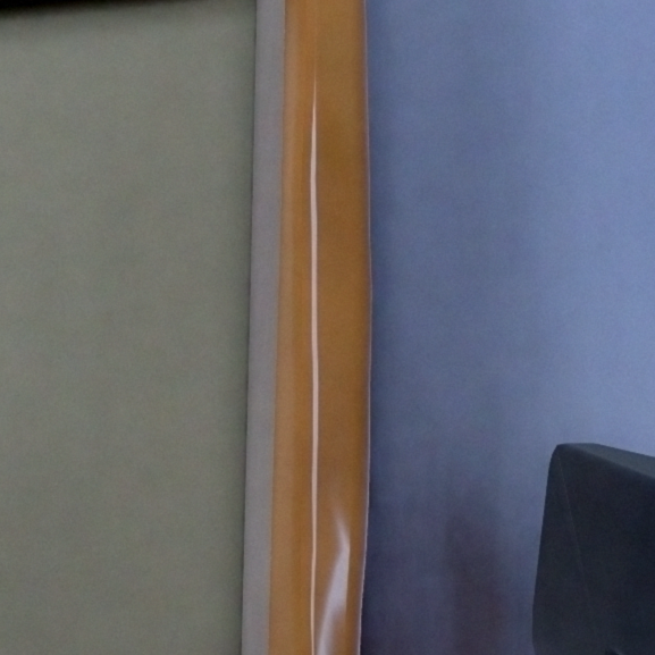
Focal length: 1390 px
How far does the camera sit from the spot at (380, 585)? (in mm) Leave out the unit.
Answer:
129
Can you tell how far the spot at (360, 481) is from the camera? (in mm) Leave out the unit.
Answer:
99
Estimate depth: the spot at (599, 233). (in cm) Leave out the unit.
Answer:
13.5
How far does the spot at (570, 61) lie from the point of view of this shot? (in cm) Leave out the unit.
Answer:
14.0
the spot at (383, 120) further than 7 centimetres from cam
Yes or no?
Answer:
yes
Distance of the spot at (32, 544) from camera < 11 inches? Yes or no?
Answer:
yes
